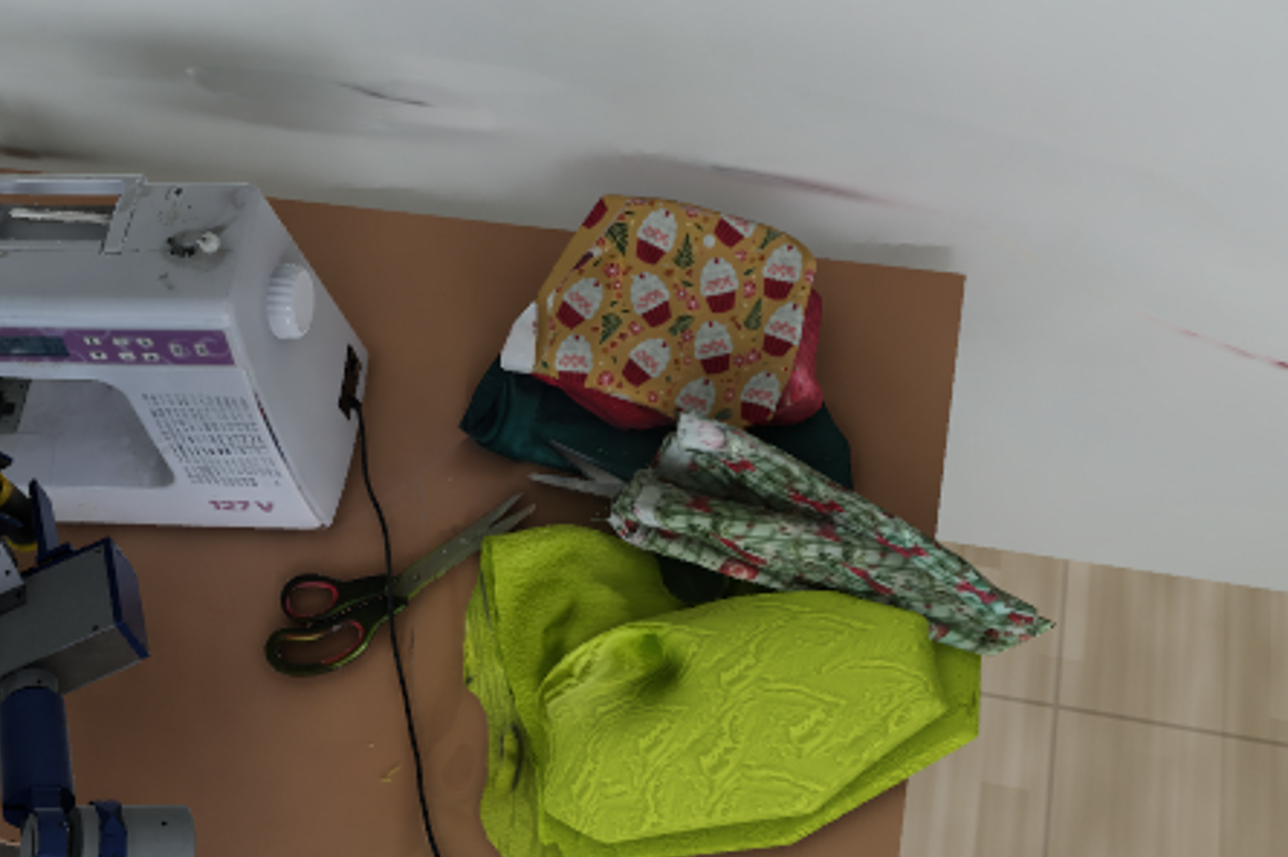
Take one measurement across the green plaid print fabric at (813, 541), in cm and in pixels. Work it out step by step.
Physical span ≈ 32.4 cm
Opposite edges: (644, 469), (1035, 636)
Span in the image = √((1035 - 644)² + (636 - 469)²) = 425 px
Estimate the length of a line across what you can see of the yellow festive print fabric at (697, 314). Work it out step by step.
Physical span ≈ 21.6 cm
Opposite edges: (551, 272), (798, 344)
Span in the image = √((798 - 551)² + (344 - 272)²) = 257 px
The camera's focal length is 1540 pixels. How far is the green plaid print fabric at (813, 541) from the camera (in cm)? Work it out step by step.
Depth = focal length · physical span / span in the image = 1540 · 32.4 / 425 = 117.4 cm
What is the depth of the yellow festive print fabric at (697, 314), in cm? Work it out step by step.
Depth = focal length · physical span / span in the image = 1540 · 21.6 / 257 = 129.4 cm
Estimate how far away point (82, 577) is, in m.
1.065
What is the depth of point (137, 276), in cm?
109.9
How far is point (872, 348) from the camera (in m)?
1.323
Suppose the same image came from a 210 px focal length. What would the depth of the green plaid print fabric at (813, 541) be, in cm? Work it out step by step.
Depth = focal length · physical span / span in the image = 210 · 32.4 / 425 = 16.0 cm
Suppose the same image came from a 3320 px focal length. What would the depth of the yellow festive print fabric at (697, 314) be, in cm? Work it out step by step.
Depth = focal length · physical span / span in the image = 3320 · 21.6 / 257 = 279.0 cm
